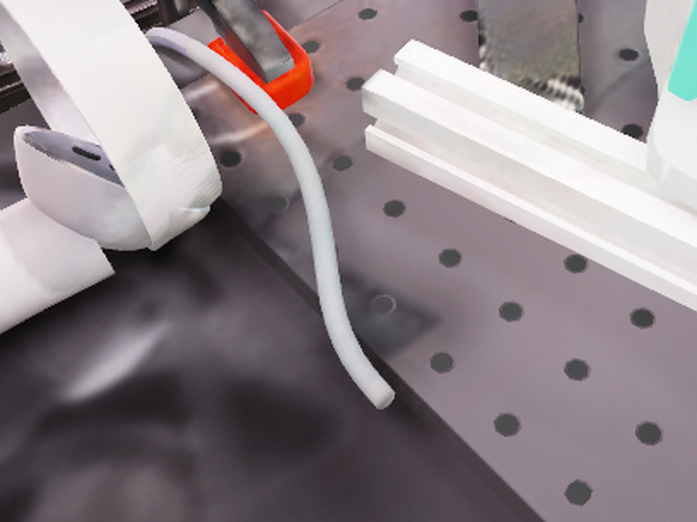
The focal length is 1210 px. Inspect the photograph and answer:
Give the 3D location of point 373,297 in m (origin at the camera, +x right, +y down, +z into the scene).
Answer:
(0.007, 0.010, 0.349)

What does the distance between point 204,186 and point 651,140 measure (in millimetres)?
124

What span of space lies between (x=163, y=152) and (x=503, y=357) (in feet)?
0.35

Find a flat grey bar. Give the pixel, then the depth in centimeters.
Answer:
(547, 69), 38.3 centimeters

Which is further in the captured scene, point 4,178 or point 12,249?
point 4,178

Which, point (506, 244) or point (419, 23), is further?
point (419, 23)

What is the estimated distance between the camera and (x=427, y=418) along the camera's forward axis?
1.087 ft

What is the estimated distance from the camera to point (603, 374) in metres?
0.33

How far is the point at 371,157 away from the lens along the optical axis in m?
0.38

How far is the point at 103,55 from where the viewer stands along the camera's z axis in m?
0.31

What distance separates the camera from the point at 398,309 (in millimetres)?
345

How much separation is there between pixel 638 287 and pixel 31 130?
7.12 inches

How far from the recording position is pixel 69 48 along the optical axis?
311 mm

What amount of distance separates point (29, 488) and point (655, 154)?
0.618 feet

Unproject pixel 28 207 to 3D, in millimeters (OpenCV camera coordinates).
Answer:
(-90, -15, 343)

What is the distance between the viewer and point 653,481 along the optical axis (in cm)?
30.7

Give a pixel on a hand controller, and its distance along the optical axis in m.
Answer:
(84,45), 0.312 m

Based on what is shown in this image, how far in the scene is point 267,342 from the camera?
1.167ft
